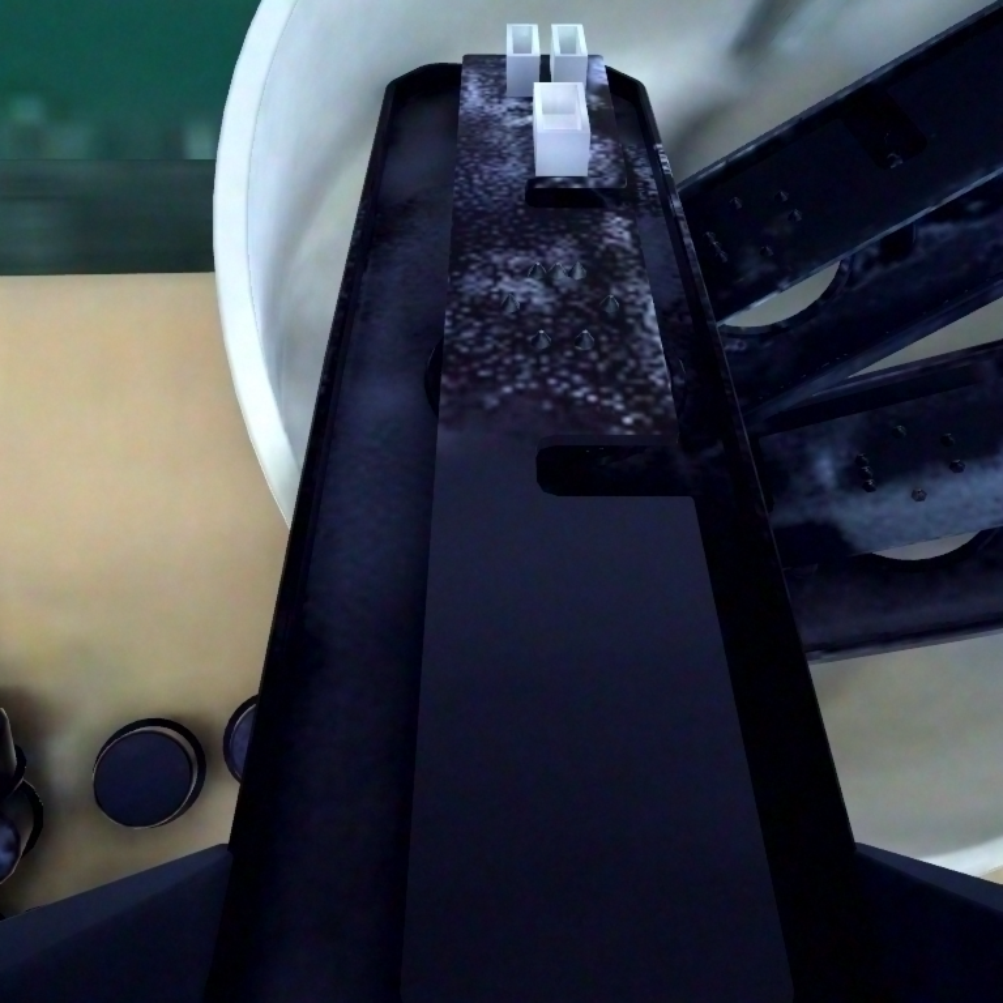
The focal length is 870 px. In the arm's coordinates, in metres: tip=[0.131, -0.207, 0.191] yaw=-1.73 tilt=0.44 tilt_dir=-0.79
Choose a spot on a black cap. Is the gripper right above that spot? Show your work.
Black cap: at (146, 762)
Going straight down, the gripper lands at: (374, 772)
Gap right in the image ≈ -0.043 m
Gap up in the image ≈ 0.005 m
Image right, in the arm's axes = (cos(yaw), sin(yaw)) = (cos(-1.73), sin(-1.73)) = (-0.159, -0.987)
Image up, in the arm's axes = (-sin(yaw), cos(yaw)) = (0.987, -0.159)
Move = gap right * image right + gap up * image up = -0.043 * (-0.159, -0.987) + 0.005 * (0.987, -0.159) = (0.012, 0.042) m
New position = tip + move = (0.131, -0.207) + (0.012, 0.042) = (0.143, -0.165) m
Length of the move = sqrt(0.012^2 + 0.042^2) = 0.044 m
Lined up (within 0.02 m)? 0.044 >= 0.02, so no
